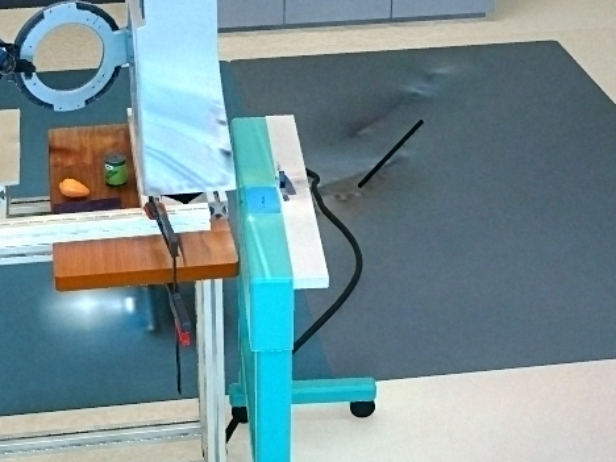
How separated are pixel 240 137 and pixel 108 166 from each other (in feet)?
0.92

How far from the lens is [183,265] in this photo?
2.28 metres

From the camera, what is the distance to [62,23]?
2495 millimetres

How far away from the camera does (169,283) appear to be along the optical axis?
2.29m

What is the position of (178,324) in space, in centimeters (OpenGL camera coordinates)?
(-22.4, -16.2, -223.9)

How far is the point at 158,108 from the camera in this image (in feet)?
7.64

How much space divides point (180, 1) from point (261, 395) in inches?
27.62

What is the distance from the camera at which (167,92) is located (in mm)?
2316

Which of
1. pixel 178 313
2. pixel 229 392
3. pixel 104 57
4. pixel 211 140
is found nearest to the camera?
pixel 178 313

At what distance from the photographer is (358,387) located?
3.03 m

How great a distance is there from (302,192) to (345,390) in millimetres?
759

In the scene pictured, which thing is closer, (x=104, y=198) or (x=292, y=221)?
(x=292, y=221)

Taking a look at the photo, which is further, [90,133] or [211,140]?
[90,133]

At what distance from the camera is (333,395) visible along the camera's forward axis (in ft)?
9.94

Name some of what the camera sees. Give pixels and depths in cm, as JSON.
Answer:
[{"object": "washing machine door", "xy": [51, 40], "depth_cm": 250.7}]

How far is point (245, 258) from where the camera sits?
89.37 inches

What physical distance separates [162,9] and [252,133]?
18.00 inches

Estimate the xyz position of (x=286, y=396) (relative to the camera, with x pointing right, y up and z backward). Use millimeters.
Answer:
(-38, -293, -2294)
